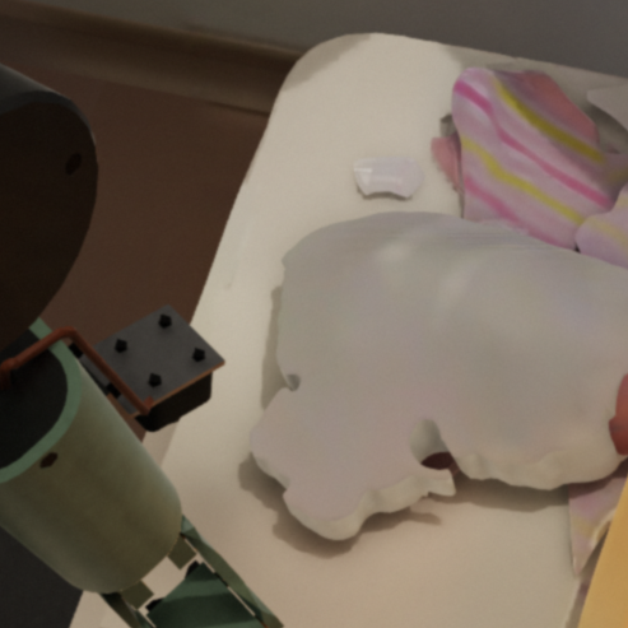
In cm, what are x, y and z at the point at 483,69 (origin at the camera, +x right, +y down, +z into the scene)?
(8.0, -11.6, 103.3)

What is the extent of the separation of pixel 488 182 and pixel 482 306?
11.3cm

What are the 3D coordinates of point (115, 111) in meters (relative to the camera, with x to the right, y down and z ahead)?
(-0.186, -0.190, 2.050)

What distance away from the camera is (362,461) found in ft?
2.924

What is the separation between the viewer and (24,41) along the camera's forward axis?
2.061 metres

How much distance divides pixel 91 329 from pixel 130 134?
22.8cm

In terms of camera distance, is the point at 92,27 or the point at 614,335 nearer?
the point at 614,335

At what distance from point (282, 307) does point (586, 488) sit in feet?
0.493

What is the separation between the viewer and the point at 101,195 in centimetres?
198.7

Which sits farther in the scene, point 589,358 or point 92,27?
point 92,27

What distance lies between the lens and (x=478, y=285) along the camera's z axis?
0.913 metres

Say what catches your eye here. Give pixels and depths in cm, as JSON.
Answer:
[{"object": "white scrap", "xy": [400, 171], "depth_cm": 102.2}]

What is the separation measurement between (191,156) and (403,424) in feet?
3.761

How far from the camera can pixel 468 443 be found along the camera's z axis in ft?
2.932

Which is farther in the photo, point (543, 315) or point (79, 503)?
point (543, 315)

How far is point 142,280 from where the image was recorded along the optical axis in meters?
1.927

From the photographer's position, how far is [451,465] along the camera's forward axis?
2.991 feet

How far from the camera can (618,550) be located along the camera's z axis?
0.813 metres
